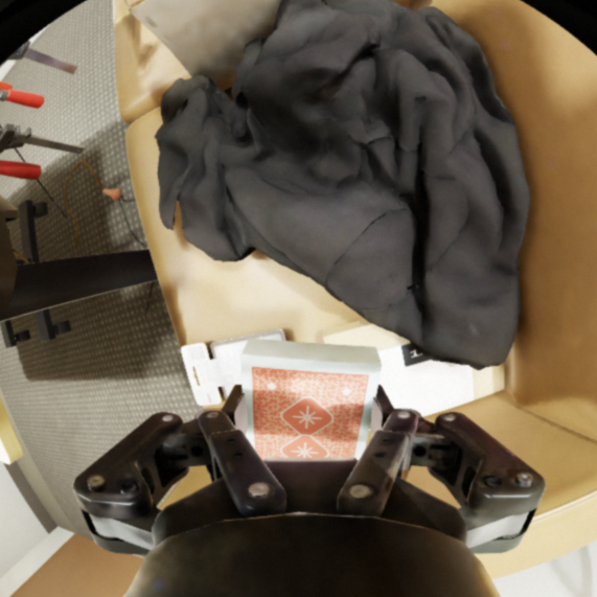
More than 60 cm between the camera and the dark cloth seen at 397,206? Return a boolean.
False

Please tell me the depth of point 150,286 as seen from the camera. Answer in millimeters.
1020 mm.

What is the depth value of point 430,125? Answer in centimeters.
22.8 cm.

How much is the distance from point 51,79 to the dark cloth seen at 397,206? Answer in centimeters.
172.6 cm.

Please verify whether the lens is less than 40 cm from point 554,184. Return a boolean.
True

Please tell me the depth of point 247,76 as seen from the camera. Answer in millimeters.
245 mm.

